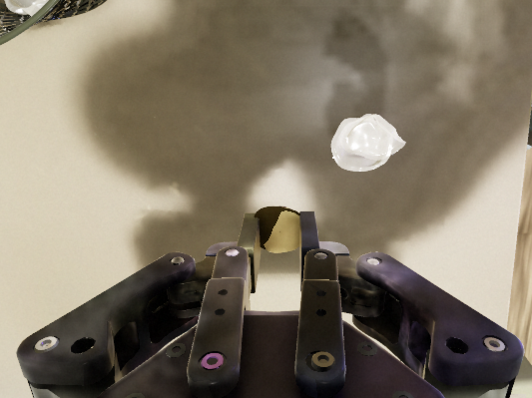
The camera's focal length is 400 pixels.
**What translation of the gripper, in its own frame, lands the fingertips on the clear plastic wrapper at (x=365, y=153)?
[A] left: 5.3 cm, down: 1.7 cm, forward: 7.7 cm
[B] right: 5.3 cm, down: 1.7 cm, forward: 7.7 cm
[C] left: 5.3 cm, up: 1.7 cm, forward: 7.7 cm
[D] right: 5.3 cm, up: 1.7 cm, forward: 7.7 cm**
[D] right: 5.3 cm, up: 1.7 cm, forward: 7.7 cm

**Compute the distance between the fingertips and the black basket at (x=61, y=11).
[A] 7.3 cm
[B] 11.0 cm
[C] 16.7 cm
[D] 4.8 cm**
[C] 16.7 cm

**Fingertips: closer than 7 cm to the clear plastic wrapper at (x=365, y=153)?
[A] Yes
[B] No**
[B] No

